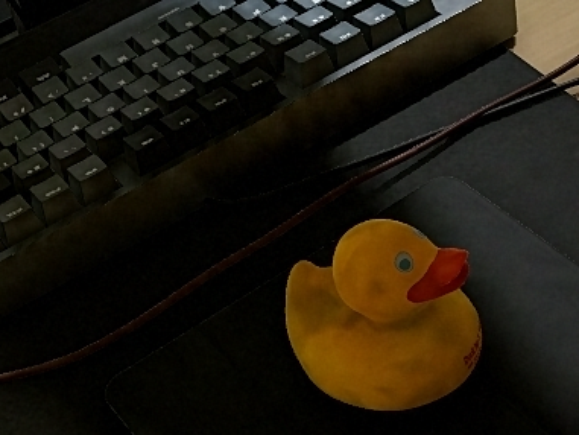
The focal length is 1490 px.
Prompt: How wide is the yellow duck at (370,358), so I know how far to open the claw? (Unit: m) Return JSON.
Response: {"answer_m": 0.067}

